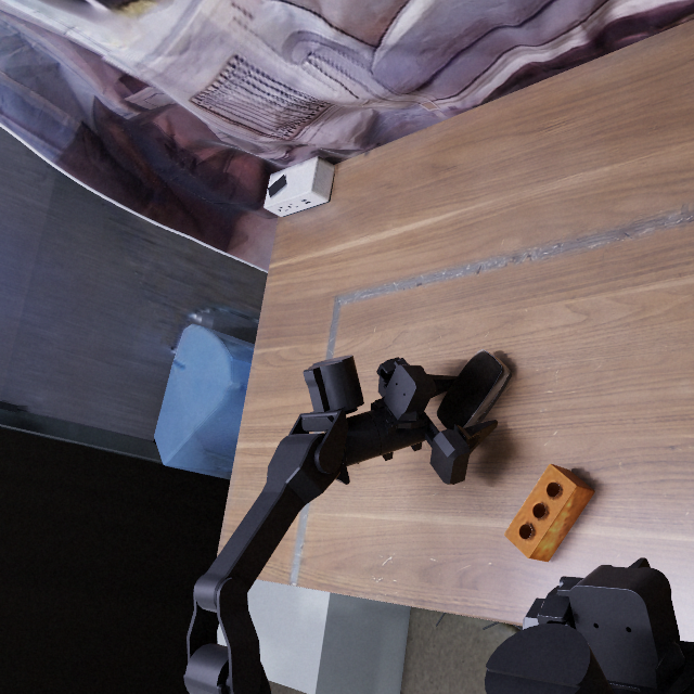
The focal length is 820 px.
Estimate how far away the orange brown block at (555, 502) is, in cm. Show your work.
Actual size ≈ 10.7 cm
Opposite edges: (522, 553), (574, 474)
Apparent size = sqrt((574 - 522)^2 + (553 - 474)^2) = 95 px
Distance from the camera = focal length * actual size / apparent size = 820 * 10.7 / 95 = 92.4 cm
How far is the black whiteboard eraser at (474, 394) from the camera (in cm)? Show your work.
Actual size ≈ 6.2 cm
Opposite edges: (454, 381), (492, 406)
Apparent size = sqrt((492 - 454)^2 + (406 - 381)^2) = 45 px
Distance from the camera = focal length * actual size / apparent size = 820 * 6.2 / 45 = 113.0 cm
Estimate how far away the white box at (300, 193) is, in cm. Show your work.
Actual size ≈ 8.4 cm
Opposite edges: (292, 166), (306, 209)
Apparent size = sqrt((306 - 292)^2 + (209 - 166)^2) = 45 px
Distance from the camera = focal length * actual size / apparent size = 820 * 8.4 / 45 = 153.1 cm
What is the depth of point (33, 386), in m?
2.513
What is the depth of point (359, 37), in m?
1.178
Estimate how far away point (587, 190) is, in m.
1.051
